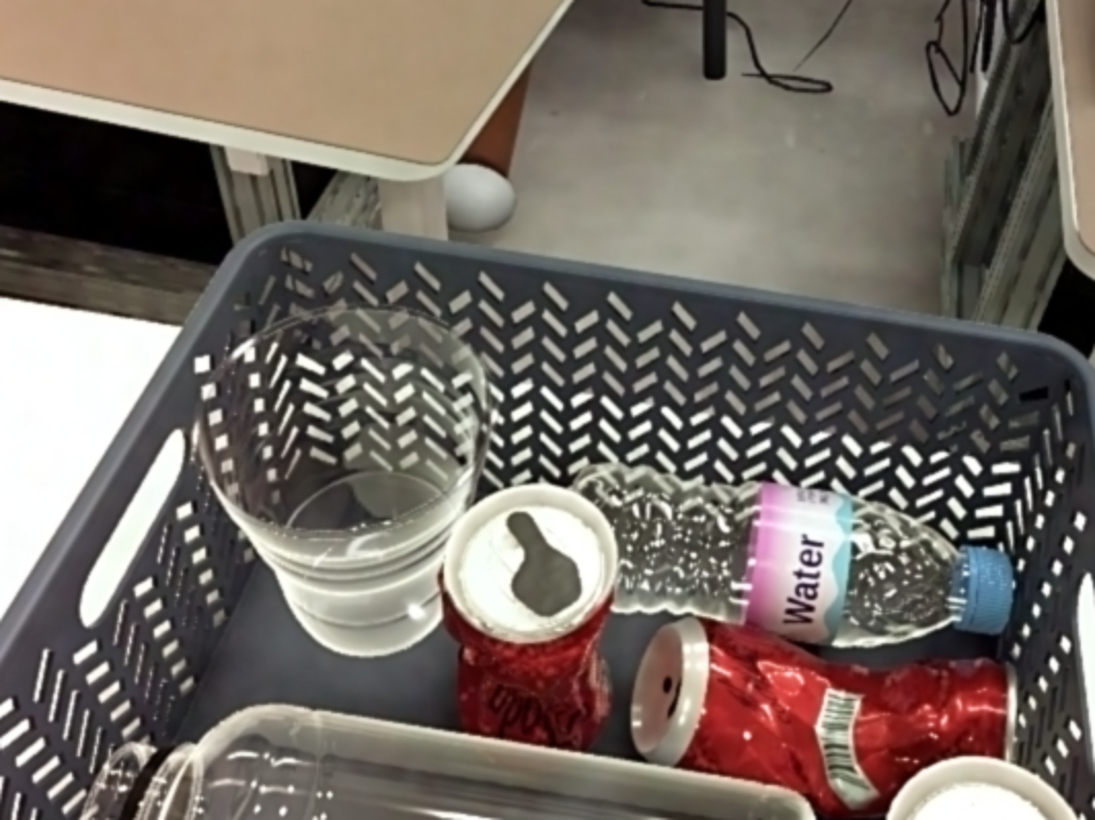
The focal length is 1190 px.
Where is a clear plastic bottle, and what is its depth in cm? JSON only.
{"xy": [697, 562], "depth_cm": 42.0}
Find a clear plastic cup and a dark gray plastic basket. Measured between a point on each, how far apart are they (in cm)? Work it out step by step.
Clear plastic cup: pixel (356, 481), depth ≈ 45.0 cm
Dark gray plastic basket: pixel (218, 656), depth ≈ 42.4 cm
Difference in the image plane ≈ 7.1 cm
Depth difference = 45.0 - 42.4 = 2.6 cm
Distance = √(difference in the image plane² + depth difference²) = √(7.1² + 2.6²) = 7.6 cm
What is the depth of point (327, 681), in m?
0.422
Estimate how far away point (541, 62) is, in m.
2.198
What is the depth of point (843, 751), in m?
0.379
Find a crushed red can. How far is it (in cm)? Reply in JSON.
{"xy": [543, 601], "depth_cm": 34.9}
